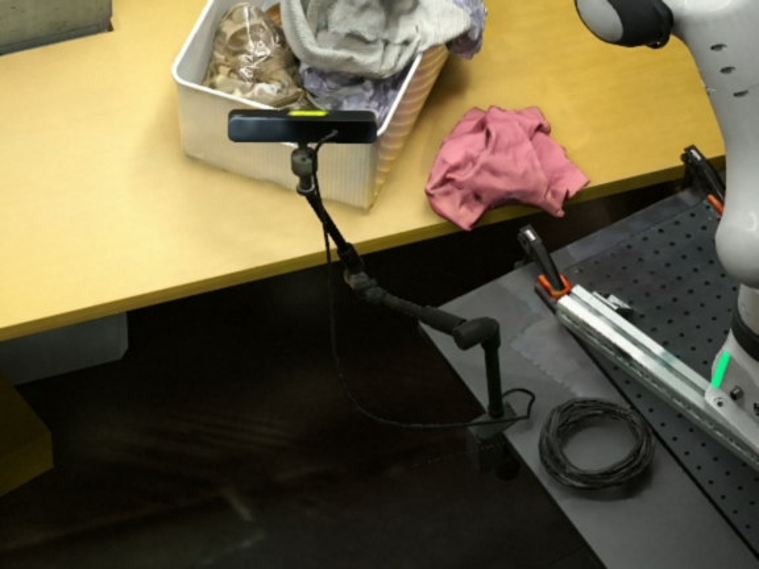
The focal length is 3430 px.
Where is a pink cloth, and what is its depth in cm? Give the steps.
Position in the image: (533, 161)
Edges: (495, 106), (510, 205)
Span in the image = sqrt((510 - 495)^2 + (205 - 106)^2) = 100 px
Physical span ≈ 13.8 cm
Depth = focal length * physical span / span in the image = 3430 * 13.8 / 100 = 473.3 cm
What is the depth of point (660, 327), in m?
4.34
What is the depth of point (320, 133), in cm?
400.1
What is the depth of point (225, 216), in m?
4.47
